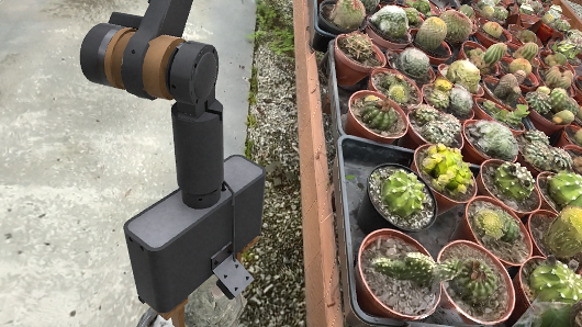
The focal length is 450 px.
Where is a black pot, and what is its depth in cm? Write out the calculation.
Pixel: (398, 211)
Endpoints: (362, 199), (434, 197)
Size in the image = √((434 - 362)² + (199 - 197)²) = 72 px
Actual size ≈ 9.7 cm
Depth = focal length × actual size / size in the image = 450 × 9.7 / 72 = 60.6 cm
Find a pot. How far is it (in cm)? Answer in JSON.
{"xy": [387, 115], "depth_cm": 66.3}
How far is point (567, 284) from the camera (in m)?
0.516
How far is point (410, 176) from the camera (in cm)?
57.1
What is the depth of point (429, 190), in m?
0.594
